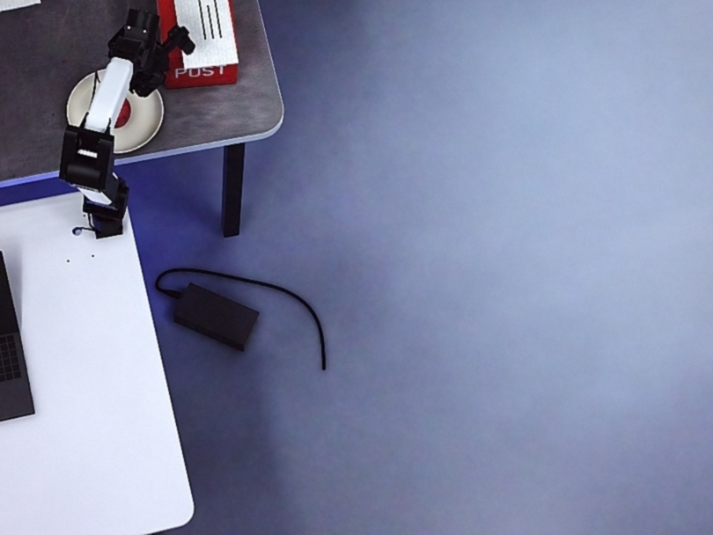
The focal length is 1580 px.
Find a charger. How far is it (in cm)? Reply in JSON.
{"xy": [235, 326], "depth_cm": 388.1}
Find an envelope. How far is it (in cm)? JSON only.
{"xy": [202, 4], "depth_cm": 326.8}
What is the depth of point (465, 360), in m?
3.973
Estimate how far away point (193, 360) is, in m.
3.896
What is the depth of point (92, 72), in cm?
334.3
